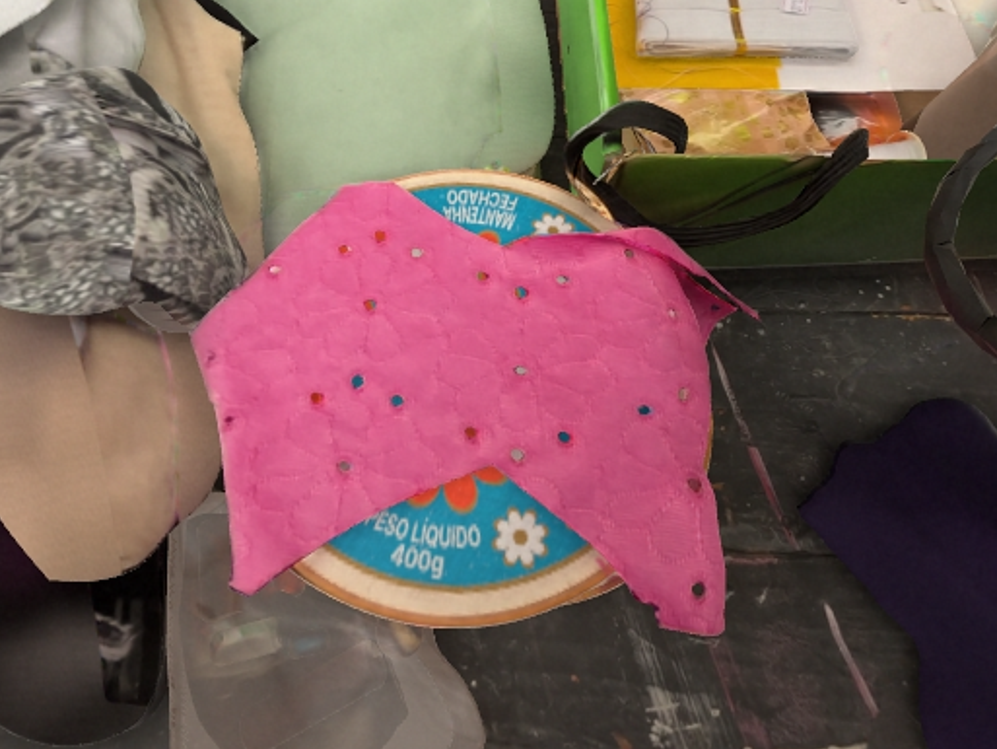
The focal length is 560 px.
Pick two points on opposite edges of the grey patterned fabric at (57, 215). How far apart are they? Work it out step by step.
True size ≈ 8.0 cm
Endpoints: (43, 313), (78, 70)
Apparent size = √((78 - 43)² + (313 - 70)²) = 246 px
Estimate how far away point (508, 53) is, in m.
0.254
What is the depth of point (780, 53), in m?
0.268
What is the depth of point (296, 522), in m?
0.141
